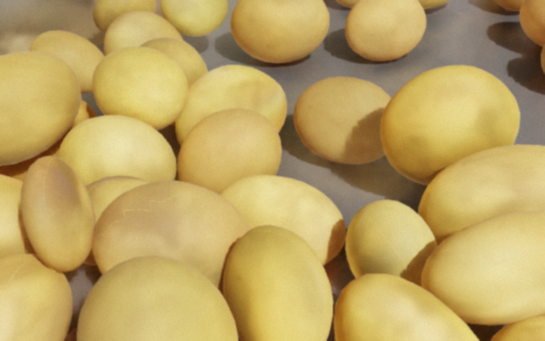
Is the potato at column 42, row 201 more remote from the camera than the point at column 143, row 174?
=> no
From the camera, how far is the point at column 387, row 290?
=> about 152 millimetres
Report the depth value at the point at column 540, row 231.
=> about 145 millimetres
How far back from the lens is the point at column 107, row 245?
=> about 177 millimetres
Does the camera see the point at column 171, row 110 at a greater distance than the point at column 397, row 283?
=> yes
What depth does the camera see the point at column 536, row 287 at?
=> about 144 millimetres
